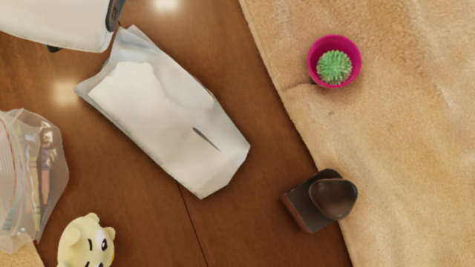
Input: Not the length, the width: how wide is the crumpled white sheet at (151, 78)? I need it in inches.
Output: 3.9
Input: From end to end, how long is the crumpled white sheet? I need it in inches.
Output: 7.4
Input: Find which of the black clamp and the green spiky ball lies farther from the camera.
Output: green spiky ball
